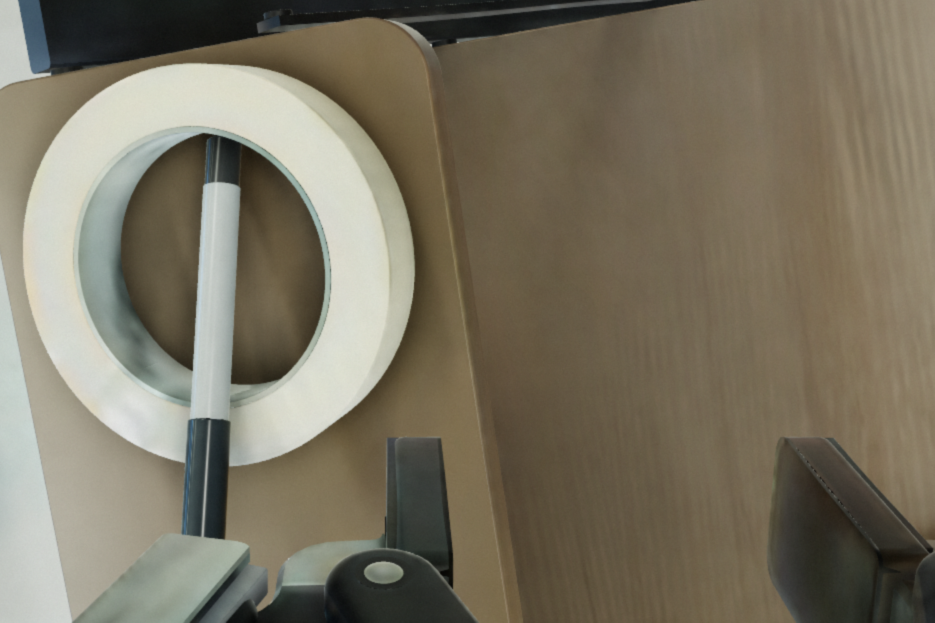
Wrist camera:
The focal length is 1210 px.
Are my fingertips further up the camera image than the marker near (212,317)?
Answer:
No.
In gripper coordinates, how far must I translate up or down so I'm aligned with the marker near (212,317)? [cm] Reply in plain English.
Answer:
The gripper's vertical error to the marker near (212,317), expressed in its own frame, is 2.4 centimetres down.
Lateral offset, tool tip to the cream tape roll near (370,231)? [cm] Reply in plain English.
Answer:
The left-right offset of the cream tape roll near (370,231) with respect to the end effector is 3.6 centimetres left.
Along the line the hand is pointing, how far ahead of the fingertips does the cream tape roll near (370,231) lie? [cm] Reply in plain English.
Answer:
Along where the gripper points, the separation between its tips and the cream tape roll near (370,231) is 15.9 centimetres.
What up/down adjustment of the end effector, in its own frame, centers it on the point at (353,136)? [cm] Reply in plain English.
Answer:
The up/down move of the end effector in its own frame that lines it up with the point at (353,136) is 2.5 centimetres up.
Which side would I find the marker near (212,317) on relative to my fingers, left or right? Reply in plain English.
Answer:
To line up with the marker near (212,317), the gripper must shift left.
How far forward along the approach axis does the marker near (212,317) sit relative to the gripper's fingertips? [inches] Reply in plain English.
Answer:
In the gripper's forward direction, the gap from the tips to the marker near (212,317) measures 6.6 inches.
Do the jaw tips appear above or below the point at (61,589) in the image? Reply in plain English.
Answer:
In the image, the jaw tips are above the point at (61,589).
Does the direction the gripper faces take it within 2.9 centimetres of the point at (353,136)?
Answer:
no
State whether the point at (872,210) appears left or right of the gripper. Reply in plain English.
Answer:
Horizontally, the point at (872,210) is offset from the gripper to the right.
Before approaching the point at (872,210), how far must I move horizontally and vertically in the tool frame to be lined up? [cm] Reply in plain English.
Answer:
To center the point at (872,210) on the tool axis, the gripper moves 14.2 centimetres right and 1.5 centimetres down.
